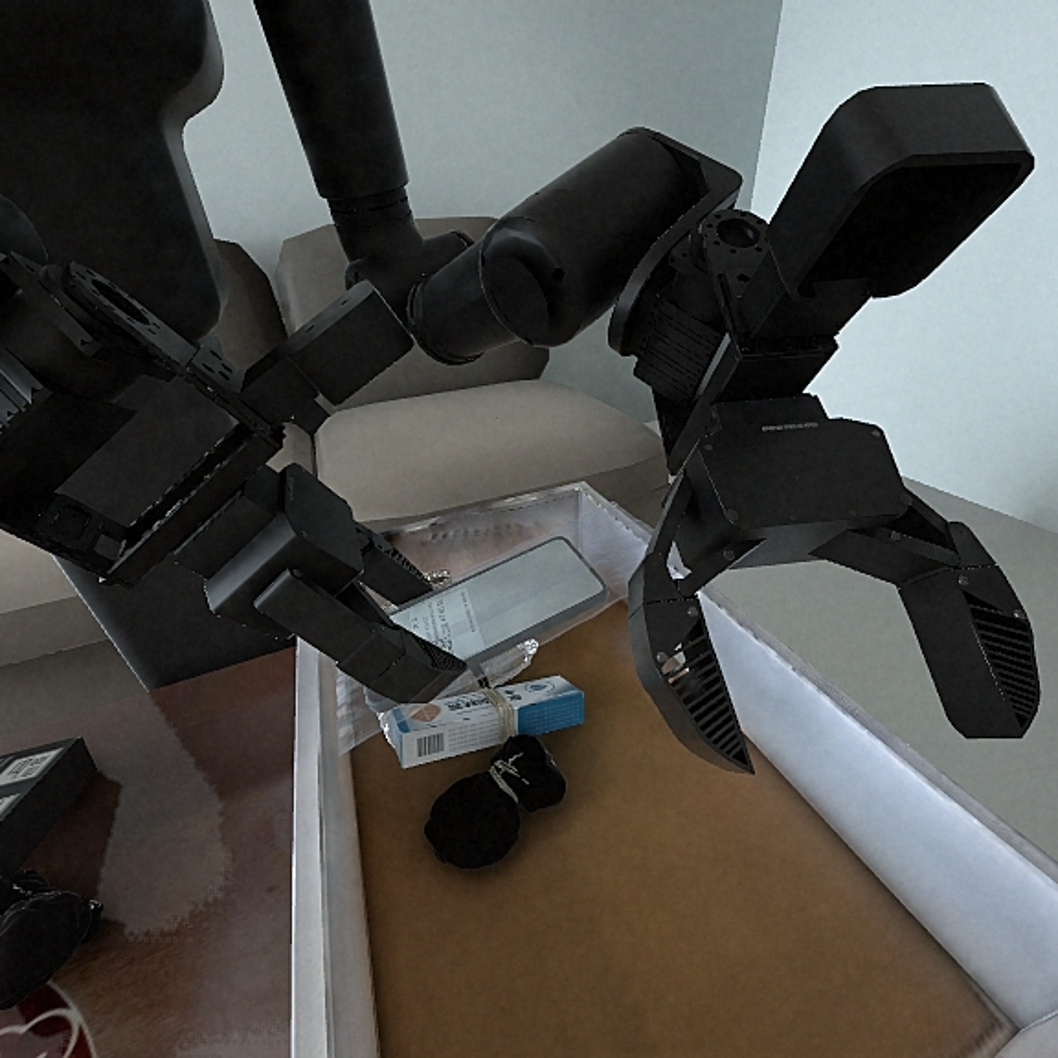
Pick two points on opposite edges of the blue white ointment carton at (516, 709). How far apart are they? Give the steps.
Physical size: about 15.0 cm
Endpoints: (393, 741), (584, 692)
Size in pixels = sqrt((584 - 393)^2 + (741 - 692)^2) = 197 px
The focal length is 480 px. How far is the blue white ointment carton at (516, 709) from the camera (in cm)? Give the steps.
Distance from the camera = focal length * physical size / size in pixels = 480 * 15.0 / 197 = 36.5 cm
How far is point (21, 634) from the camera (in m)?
0.805
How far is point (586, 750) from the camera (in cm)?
38.8
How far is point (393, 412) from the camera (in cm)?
148.7
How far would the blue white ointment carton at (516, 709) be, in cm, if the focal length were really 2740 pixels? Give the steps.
Distance from the camera = focal length * physical size / size in pixels = 2740 * 15.0 / 197 = 208.6 cm
